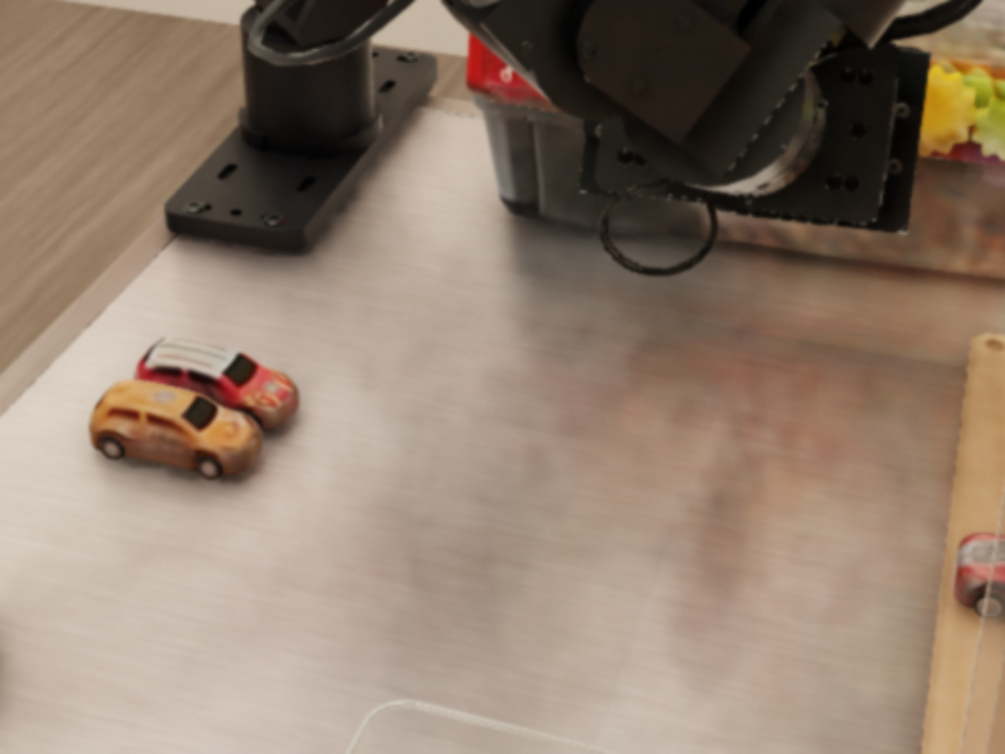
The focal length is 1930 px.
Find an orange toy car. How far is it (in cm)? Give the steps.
Position in the image: (174, 418)
Endpoints: (90, 412), (262, 447)
Size in the image = √((262 − 90)² + (447 − 412)²) = 176 px
Physical size ≈ 6.6 cm
Distance from the camera = focal length × physical size / size in the image = 1930 × 6.6 / 176 = 72.4 cm
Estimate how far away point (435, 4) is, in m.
2.674
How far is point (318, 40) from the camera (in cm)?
88.0
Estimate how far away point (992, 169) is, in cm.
80.5
